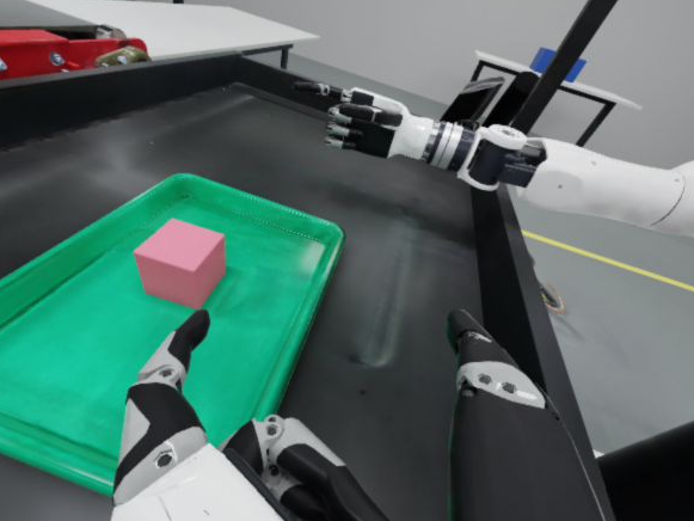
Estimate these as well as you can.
<question>Find the true width of the pink block near [170, 256]. Report lengths in millimetres.</question>
<answer>around 89 millimeters</answer>
<question>How far back from the lens is the pink block near [170, 256]? Report lengths in millimetres.</question>
<answer>around 278 millimeters</answer>
